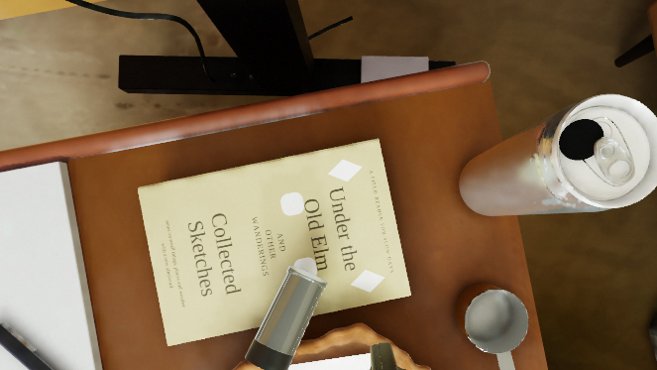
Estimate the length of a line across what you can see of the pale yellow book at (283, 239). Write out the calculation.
Physical size: about 20.6 cm
Edge pixels: (152, 266), (395, 217)
Size in the image = sqrt((395 - 152)^2 + (266 - 217)^2) = 248 px
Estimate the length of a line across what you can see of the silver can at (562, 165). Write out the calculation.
Physical size: about 5.1 cm
Edge pixels: (547, 117), (578, 212)
Size in the image = sqrt((578 - 547)^2 + (212 - 117)^2) = 100 px
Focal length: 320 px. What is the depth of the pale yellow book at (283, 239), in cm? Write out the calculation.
Distance from the camera = focal length * physical size / size in the image = 320 * 20.6 / 248 = 26.6 cm
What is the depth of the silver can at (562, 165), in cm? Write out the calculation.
Distance from the camera = focal length * physical size / size in the image = 320 * 5.1 / 100 = 16.3 cm
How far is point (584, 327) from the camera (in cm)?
74.9
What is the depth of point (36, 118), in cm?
75.1
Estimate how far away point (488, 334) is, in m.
0.296
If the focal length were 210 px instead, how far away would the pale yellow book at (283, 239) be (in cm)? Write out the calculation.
Distance from the camera = focal length * physical size / size in the image = 210 * 20.6 / 248 = 17.4 cm
